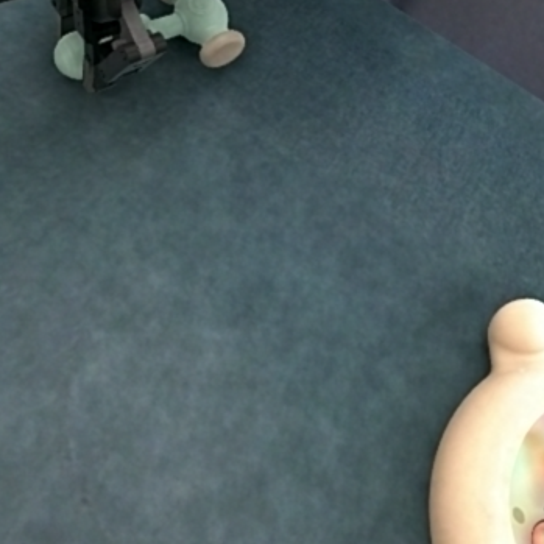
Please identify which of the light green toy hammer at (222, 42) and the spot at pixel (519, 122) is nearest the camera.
Should be the light green toy hammer at (222, 42).
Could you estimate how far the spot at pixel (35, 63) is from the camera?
I'd say 539 mm.
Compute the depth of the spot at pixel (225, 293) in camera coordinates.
About 507 mm.
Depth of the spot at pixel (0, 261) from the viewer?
It's about 481 mm away.
